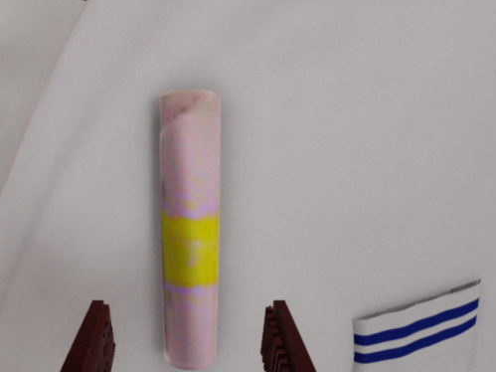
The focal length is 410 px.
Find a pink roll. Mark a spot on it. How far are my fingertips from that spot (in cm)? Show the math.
Where the fingertips would meet: at (188, 329), depth ~ 13.9 cm
Pink roll: at (185, 342), depth ~ 22.1 cm
Forward = object depth - fingertip depth = 22.1 - 13.9 = 8.2 cm
Right of the fingertips ~ -0.2 cm
Down from the fingertips ~ 3.0 cm
Distance = sqrt(forward**2 + right**2 + down**2) = sqrt(8.2**2 + (-0.2)**2 + 3.0**2) = 8.7 cm
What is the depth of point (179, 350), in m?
0.223
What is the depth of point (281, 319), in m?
0.124
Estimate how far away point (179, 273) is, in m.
0.212
